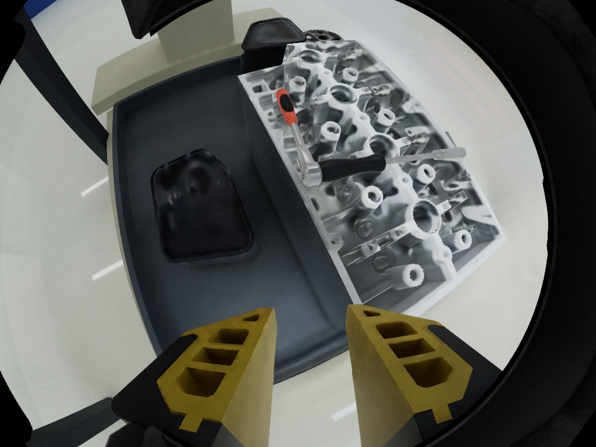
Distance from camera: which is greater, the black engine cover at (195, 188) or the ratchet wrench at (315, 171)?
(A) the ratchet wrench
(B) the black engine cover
(B)

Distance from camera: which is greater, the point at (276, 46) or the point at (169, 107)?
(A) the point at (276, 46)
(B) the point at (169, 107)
(B)

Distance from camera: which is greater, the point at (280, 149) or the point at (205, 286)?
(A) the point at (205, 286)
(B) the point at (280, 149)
(A)

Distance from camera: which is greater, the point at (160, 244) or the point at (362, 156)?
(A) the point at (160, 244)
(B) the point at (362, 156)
(A)

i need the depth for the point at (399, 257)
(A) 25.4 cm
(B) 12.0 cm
(A)

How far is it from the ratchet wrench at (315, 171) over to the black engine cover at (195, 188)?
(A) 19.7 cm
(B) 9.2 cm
(A)

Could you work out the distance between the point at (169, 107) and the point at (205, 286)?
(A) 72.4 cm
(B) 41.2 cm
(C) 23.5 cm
(B)

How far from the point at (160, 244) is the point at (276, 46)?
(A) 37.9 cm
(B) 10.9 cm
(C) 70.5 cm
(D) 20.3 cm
(A)

